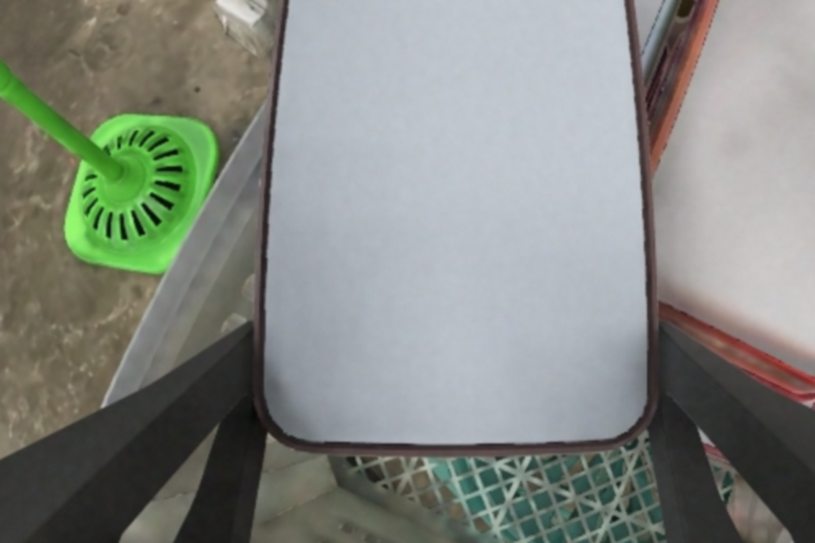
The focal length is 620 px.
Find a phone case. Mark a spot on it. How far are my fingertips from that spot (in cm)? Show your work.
Where the fingertips would meet: at (456, 348), depth ≈ 11.6 cm
Phone case: at (449, 193), depth ≈ 11.0 cm
Forward = object depth − fingertip depth = 11.0 − 11.6 = -0.6 cm
Right of the fingertips ≈ -0.1 cm
Down from the fingertips ≈ -2.9 cm
Straight-line distance = √(forward² + right² + down²) = √((-0.6)² + (-0.1)² + (-2.9)²) = 3.0 cm
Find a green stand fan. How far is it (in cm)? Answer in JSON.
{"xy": [147, 193], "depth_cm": 94.1}
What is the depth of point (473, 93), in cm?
11.4
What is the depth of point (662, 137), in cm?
16.3
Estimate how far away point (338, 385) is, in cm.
10.5
